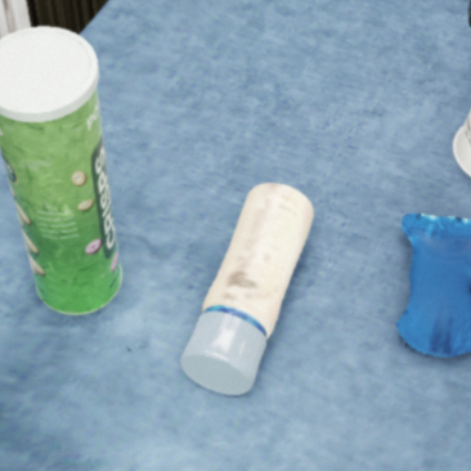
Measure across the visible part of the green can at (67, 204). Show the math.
True size ≈ 6.4 cm
Endpoints: (17, 214), (110, 197)
Size in the image = √((110 - 17)² + (214 - 197)²) = 95 px
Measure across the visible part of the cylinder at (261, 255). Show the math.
True size ≈ 5.0 cm
Endpoints: (230, 243), (293, 268)
Size in the image = √((293 - 230)² + (268 - 243)²) = 68 px
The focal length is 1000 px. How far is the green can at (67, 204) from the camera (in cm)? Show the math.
Depth = focal length × true size / size in the image = 1000 × 6.4 / 95 = 67.4 cm
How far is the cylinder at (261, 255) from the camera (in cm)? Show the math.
Depth = focal length × true size / size in the image = 1000 × 5.0 / 68 = 73.5 cm
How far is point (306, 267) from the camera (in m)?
0.78
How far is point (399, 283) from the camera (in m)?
0.76
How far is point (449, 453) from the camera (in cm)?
68.0
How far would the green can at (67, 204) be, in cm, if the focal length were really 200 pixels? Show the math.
Depth = focal length × true size / size in the image = 200 × 6.4 / 95 = 13.5 cm
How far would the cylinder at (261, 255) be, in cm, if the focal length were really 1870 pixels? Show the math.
Depth = focal length × true size / size in the image = 1870 × 5.0 / 68 = 137.5 cm
